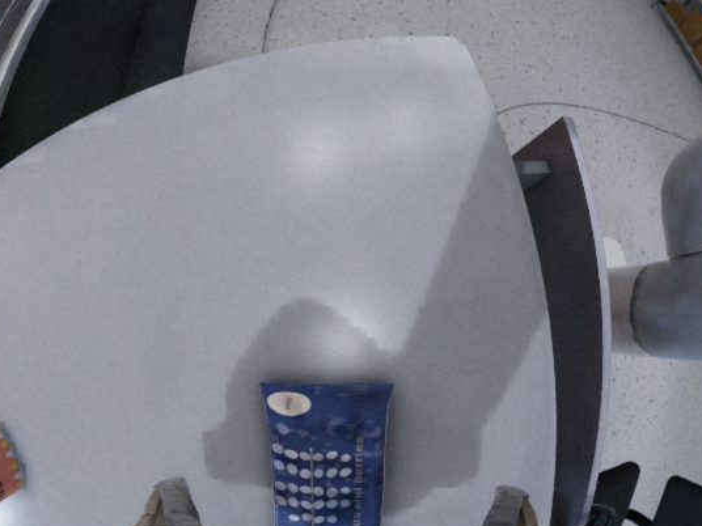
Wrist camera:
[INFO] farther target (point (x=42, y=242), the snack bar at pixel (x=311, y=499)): point (x=42, y=242)
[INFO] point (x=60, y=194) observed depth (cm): 16.9
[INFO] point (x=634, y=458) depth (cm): 93.0
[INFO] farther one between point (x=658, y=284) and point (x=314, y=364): point (x=658, y=284)
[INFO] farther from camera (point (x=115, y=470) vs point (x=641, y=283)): point (x=641, y=283)
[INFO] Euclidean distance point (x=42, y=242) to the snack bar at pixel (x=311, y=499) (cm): 25.4
